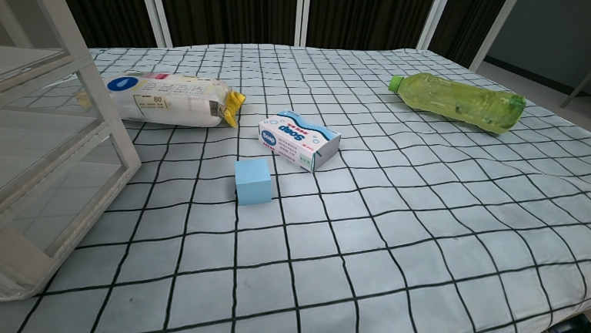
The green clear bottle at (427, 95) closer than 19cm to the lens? No
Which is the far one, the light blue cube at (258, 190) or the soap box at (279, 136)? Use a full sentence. Ranking the light blue cube at (258, 190) and the soap box at (279, 136) by depth, the farther comes out as the soap box.
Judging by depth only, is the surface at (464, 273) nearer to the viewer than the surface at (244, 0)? Yes
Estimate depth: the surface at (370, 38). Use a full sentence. In this image, the depth of the surface at (370, 38) is roughly 95.2cm.
